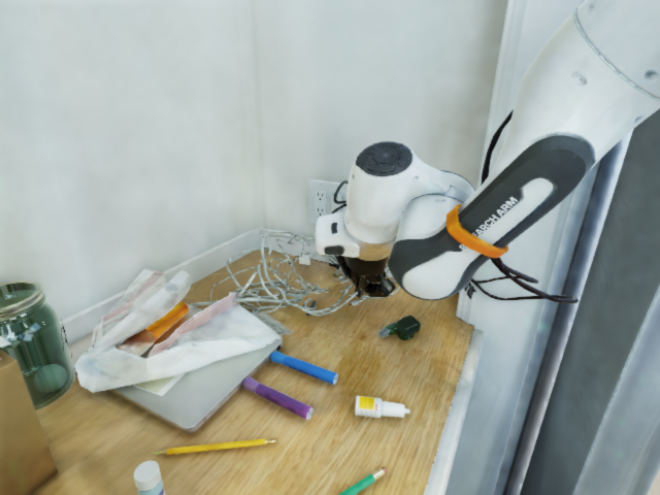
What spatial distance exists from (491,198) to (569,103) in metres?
0.098

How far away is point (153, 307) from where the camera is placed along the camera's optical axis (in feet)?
2.177

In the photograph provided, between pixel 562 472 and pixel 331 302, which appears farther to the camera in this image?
pixel 331 302

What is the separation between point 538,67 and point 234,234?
0.799m

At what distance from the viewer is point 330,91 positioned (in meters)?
0.848

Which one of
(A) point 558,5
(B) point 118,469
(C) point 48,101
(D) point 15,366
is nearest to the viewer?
(D) point 15,366

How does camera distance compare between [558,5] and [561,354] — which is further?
[561,354]

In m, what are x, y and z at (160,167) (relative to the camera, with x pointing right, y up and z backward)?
(-0.337, 0.159, -0.764)

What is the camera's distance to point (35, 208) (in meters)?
0.584

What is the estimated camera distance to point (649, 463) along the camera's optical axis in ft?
1.745

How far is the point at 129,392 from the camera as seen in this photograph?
1.833ft

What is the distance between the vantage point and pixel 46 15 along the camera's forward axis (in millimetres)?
549

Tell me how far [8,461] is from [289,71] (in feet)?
2.700

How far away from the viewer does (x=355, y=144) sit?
86.4cm

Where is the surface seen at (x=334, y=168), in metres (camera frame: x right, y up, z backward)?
(0.011, 0.186, -0.909)

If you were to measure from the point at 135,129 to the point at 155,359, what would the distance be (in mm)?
416

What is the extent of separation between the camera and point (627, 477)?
0.556 m
